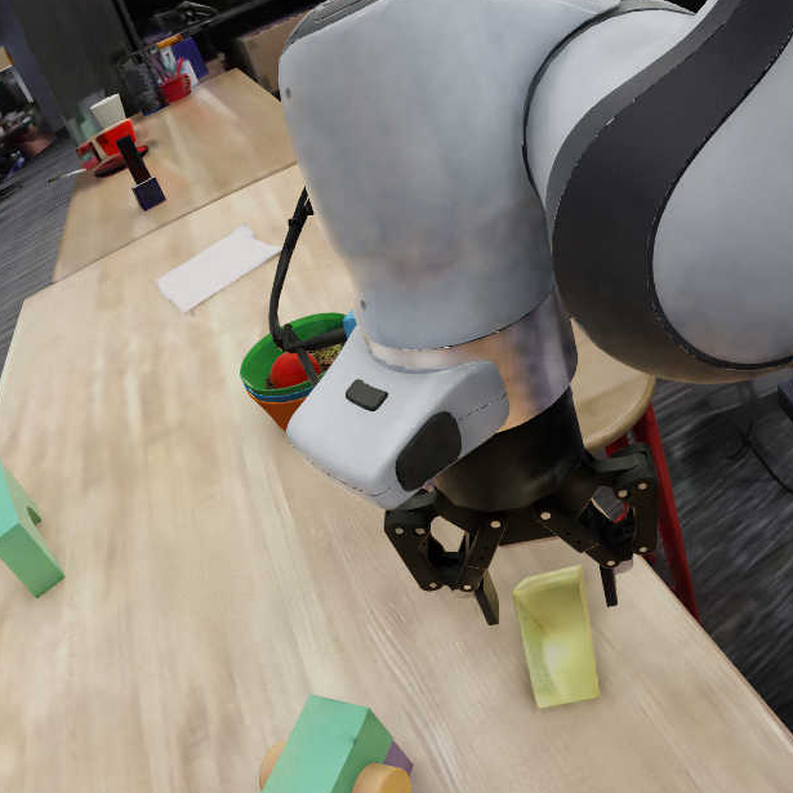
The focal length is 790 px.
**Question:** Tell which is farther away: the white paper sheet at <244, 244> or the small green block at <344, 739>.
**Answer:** white paper sheet

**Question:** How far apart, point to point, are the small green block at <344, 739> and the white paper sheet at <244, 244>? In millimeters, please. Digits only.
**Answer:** 911

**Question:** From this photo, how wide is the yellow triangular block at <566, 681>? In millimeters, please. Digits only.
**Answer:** 41

